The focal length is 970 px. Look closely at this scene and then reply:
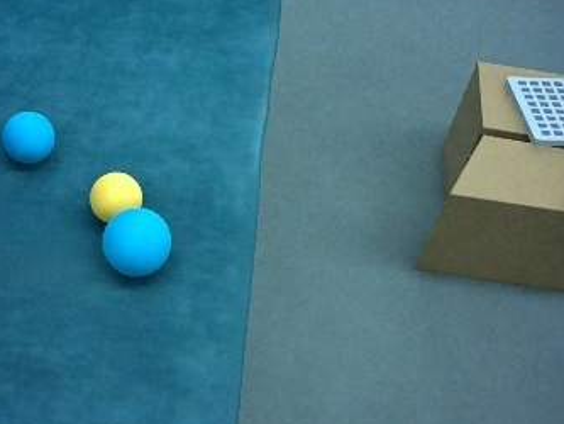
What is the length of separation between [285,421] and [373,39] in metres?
0.88

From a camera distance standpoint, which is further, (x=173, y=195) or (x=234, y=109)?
(x=234, y=109)

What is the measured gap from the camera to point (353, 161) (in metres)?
1.91

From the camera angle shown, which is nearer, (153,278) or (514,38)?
(153,278)

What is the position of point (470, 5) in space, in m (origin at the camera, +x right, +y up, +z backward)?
(0.414, 0.455, -2.175)

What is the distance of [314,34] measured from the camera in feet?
6.82

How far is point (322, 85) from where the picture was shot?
200.5cm

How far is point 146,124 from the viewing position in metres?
1.01

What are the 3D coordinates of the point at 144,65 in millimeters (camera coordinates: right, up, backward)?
(-149, 159, -1050)

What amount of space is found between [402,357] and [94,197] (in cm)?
91.4

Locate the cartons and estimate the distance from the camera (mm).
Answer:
(510, 180), 1605 mm

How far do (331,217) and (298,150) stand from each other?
163 mm

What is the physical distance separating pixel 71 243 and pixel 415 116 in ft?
3.89

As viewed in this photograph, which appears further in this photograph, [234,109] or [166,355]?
[234,109]

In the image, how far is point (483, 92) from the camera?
66.98 inches

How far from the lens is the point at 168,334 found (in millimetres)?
883

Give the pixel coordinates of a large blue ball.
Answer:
(136, 246)

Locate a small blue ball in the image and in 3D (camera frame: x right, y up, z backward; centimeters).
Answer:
[36, 131], at (-23.7, 7.8, -93.1)

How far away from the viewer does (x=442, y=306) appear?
176.0 centimetres

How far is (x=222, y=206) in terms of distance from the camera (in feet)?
3.16
